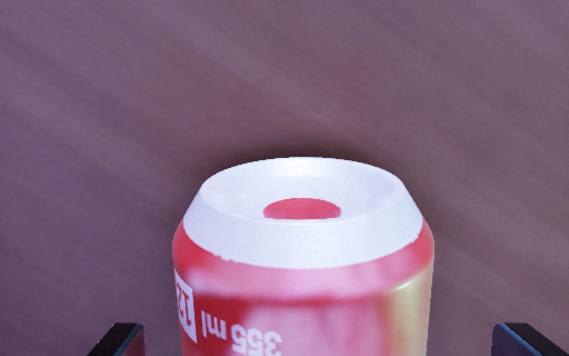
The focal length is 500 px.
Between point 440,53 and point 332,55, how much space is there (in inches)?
1.26

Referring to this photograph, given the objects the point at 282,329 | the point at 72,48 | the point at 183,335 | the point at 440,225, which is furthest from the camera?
the point at 440,225

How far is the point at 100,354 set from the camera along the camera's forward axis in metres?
0.10

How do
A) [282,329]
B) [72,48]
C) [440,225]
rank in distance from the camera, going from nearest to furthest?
[282,329], [72,48], [440,225]

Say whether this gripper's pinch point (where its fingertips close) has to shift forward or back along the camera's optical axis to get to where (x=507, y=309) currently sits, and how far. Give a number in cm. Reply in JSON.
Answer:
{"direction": "forward", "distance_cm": 3.9}

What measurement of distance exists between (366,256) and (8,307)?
0.13m

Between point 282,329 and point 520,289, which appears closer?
point 282,329

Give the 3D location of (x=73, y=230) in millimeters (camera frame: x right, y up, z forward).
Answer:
(-68, -17, 160)

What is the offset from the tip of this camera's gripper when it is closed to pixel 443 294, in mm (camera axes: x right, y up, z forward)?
(46, 3, 36)

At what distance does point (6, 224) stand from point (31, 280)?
0.069ft

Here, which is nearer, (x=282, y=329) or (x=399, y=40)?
(x=282, y=329)

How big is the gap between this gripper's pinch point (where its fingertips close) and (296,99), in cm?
6.9

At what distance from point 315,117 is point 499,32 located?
2.32 inches

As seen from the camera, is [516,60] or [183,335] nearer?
[183,335]

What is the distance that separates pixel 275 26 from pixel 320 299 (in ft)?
0.27

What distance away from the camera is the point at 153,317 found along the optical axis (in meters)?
0.17

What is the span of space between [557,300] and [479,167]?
6.0cm

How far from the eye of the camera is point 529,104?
15.2 cm

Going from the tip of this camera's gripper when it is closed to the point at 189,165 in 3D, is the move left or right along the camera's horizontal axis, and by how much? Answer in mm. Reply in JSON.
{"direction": "left", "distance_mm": 39}

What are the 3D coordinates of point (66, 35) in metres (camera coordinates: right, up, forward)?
(-0.062, 0.041, 0.141)

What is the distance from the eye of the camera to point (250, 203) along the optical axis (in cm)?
12.8

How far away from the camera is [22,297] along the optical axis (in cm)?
16.7

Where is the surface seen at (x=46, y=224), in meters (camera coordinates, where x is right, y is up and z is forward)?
(-0.076, -0.015, 0.159)

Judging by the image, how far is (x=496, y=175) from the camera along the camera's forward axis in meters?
0.16

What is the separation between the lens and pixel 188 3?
14.0 centimetres

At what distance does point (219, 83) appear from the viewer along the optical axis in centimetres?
14.7

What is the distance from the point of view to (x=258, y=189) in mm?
135
